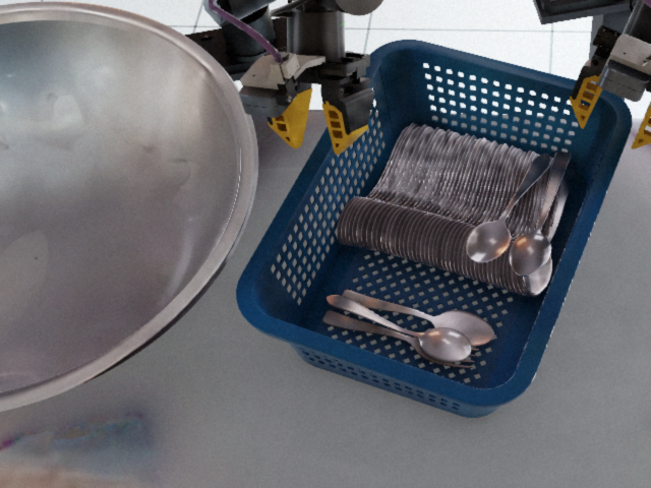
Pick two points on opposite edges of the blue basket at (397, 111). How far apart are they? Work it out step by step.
Actual span ≈ 29.4 cm
Edges: (303, 167), (575, 273)
Span in the image = √((575 - 303)² + (273 - 167)²) = 292 px
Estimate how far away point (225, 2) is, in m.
1.292
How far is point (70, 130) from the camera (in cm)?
136.5
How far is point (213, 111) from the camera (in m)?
1.235
